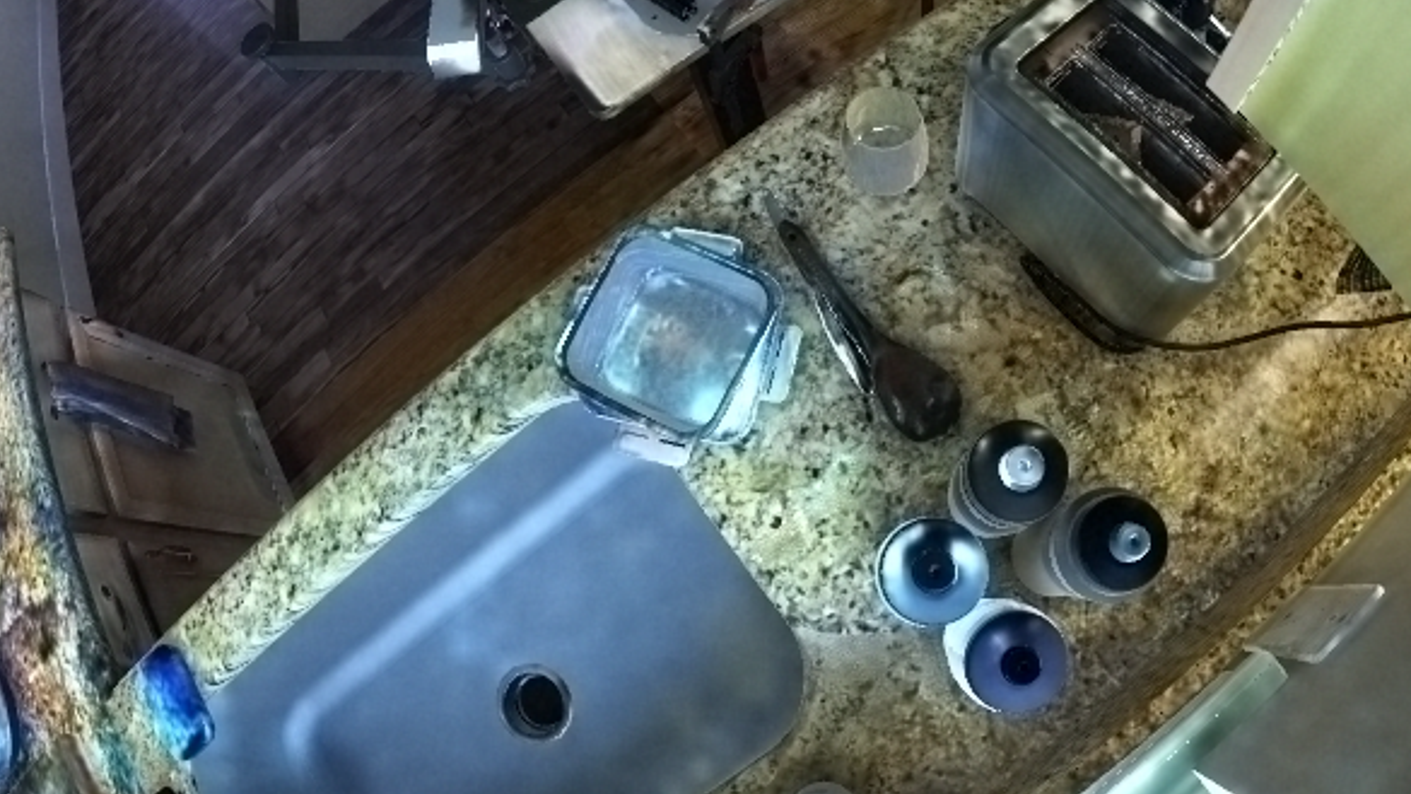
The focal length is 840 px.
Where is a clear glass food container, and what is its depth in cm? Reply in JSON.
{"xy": [633, 324], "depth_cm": 76.6}
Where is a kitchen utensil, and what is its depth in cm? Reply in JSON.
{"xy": [929, 389], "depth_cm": 74.0}
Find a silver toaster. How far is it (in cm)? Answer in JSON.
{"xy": [1084, 30], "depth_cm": 60.8}
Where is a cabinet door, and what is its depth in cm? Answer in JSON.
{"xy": [230, 488], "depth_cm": 140.2}
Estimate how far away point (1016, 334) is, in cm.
74.8
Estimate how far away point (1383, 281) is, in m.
0.610
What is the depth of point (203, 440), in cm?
140.3
